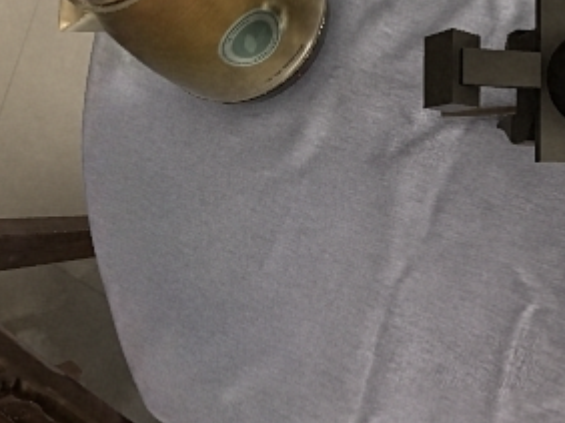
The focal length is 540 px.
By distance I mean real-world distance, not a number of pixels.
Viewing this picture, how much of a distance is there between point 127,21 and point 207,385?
34.7cm

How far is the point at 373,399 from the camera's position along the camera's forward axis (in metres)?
0.476

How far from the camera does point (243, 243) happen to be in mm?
523

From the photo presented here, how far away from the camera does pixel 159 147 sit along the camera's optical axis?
1.826 feet

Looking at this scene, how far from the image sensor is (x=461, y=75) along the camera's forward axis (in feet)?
0.954

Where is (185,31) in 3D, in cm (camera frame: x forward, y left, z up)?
(37.0, 6.5, 12.2)

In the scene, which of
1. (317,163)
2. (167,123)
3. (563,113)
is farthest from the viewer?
(167,123)

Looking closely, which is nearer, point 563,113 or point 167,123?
point 563,113

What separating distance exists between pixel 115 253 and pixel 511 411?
40.8 cm

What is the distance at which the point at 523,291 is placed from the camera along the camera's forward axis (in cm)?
42.7

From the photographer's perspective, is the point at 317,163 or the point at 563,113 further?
the point at 317,163

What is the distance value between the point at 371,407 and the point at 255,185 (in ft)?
0.749

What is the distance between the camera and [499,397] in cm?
43.6

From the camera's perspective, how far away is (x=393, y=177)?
0.466 meters

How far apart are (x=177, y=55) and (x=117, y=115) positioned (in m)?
0.203

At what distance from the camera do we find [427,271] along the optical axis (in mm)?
456

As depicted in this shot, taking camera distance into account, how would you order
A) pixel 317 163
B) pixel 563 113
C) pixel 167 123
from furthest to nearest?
pixel 167 123 → pixel 317 163 → pixel 563 113

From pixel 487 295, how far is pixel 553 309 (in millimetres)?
52

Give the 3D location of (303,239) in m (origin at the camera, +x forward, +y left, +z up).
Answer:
(0.499, -0.021, -0.026)

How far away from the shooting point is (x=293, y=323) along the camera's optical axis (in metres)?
0.505

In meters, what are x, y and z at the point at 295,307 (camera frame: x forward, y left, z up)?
(0.504, -0.013, -0.089)

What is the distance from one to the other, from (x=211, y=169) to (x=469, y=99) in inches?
11.62
